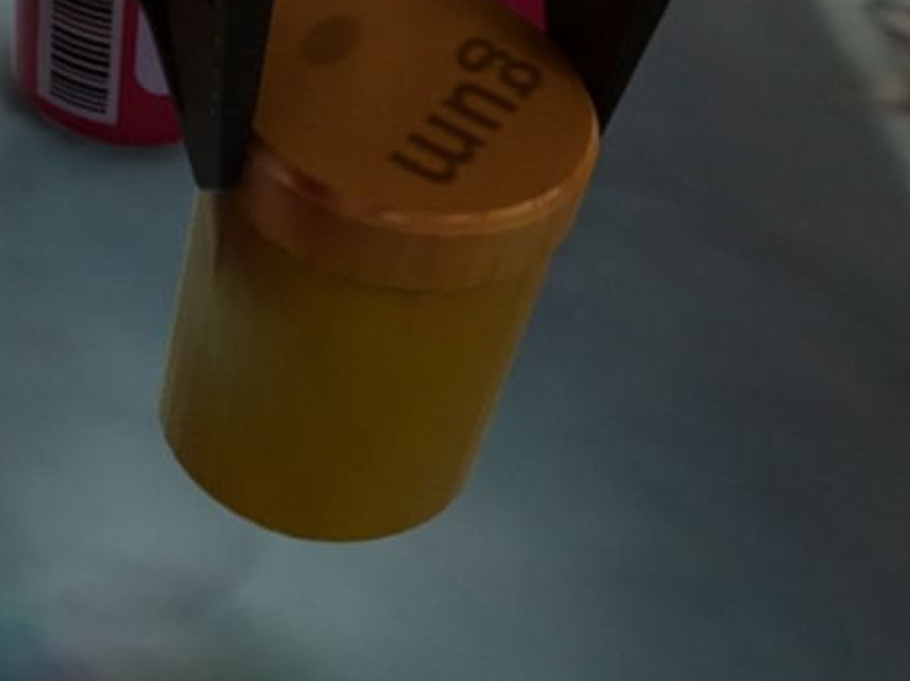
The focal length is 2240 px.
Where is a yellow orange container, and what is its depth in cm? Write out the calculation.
Pixel: (241, 398)
Endpoints: (166, 346), (494, 408)
Apparent size = √((494 - 166)² + (408 - 346)²) = 334 px
Actual size ≈ 5.9 cm
Distance = focal length × actual size / apparent size = 2240 × 5.9 / 334 = 39.6 cm
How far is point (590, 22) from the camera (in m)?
0.378
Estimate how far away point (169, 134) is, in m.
0.570
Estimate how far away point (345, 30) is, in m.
0.374
